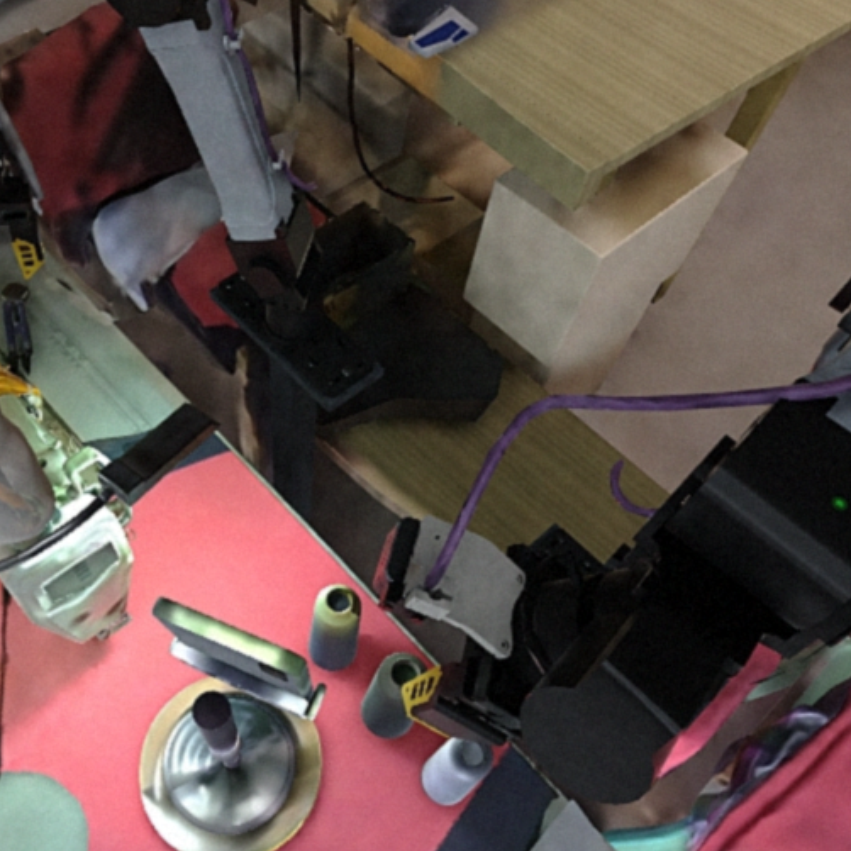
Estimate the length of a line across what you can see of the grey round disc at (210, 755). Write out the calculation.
True span: about 14.7 cm
Edges: (146, 738), (318, 786)
Span in pixels = sqrt((318 - 146)^2 + (786 - 738)^2) = 179 px
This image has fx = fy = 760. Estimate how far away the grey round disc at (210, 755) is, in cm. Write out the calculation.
Distance from the camera = focal length * true span / span in pixels = 760 * 14.7 / 179 = 62.4 cm
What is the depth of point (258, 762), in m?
0.613
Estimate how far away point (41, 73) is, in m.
1.258
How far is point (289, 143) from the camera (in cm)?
138.5
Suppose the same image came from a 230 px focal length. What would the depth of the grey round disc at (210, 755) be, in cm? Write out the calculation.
Distance from the camera = focal length * true span / span in pixels = 230 * 14.7 / 179 = 18.9 cm
